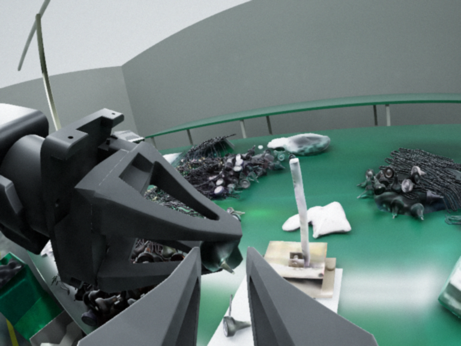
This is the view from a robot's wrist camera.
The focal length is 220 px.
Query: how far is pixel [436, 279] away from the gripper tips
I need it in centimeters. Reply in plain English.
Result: The Euclidean distance from the gripper fingertips to pixel [436, 279] is 29.9 centimeters.
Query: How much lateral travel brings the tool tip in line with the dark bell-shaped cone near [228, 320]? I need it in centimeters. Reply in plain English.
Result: The horizontal offset in the image from the tool tip to the dark bell-shaped cone near [228, 320] is 0.4 centimeters to the right.
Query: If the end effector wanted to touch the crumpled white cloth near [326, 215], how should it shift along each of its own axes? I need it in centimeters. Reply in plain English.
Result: The TCP reaches the crumpled white cloth near [326, 215] after a tool-frame translation of 17.7 centimeters to the right, 12.4 centimeters down and 20.7 centimeters forward.
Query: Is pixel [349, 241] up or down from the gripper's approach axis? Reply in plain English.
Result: In the gripper's own frame, the vertical direction toward pixel [349, 241] is down.
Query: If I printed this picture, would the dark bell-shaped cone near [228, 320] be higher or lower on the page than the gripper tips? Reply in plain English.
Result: In the picture, the dark bell-shaped cone near [228, 320] appears lower than the gripper tips.
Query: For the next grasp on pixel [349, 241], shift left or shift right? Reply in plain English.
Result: Measured against the claw, pixel [349, 241] lies right.
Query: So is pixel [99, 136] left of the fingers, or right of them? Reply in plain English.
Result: Pixel [99, 136] is positioned to the gripper's left.
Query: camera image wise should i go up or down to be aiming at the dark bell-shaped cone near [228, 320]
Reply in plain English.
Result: In this camera frame, the fingers aim at the dark bell-shaped cone near [228, 320] once they move down.
